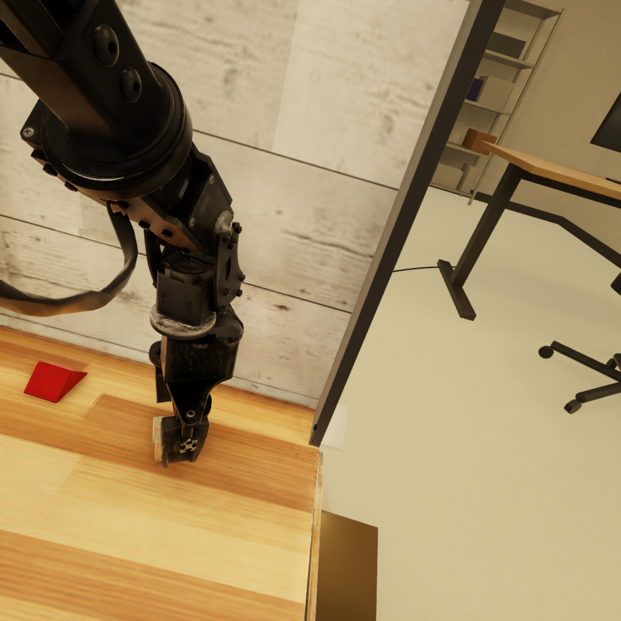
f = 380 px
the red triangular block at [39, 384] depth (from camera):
32 centimeters
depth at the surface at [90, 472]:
28 centimeters
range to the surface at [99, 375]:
35 centimeters
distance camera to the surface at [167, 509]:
27 centimeters
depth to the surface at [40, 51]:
9 centimeters
